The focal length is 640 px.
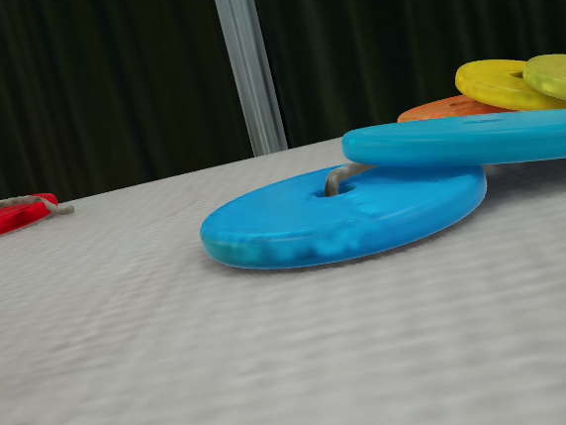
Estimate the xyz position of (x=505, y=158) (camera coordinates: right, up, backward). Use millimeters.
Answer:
(75, 18, -219)

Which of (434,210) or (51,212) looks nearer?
(434,210)

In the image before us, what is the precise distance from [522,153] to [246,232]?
96 millimetres

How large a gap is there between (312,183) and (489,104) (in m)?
0.144

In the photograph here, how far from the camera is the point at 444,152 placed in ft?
0.738

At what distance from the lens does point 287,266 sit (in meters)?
0.208

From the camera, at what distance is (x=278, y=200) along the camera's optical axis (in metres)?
0.259

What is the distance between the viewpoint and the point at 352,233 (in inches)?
7.85

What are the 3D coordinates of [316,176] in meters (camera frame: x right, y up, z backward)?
(0.015, 0.016, -0.289)

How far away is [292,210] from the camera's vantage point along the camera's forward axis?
0.237 m

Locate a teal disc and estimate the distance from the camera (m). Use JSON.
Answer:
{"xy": [378, 146], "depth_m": 0.243}

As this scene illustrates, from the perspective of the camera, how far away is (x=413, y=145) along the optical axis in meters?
0.231

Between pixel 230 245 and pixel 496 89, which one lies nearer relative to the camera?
pixel 230 245

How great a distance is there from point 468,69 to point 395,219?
21.8 centimetres

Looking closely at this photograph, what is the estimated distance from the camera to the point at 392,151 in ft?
0.780

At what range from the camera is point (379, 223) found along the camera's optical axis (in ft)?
0.655

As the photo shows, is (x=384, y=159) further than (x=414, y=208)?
Yes

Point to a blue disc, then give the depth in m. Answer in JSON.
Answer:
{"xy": [420, 206], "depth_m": 0.204}
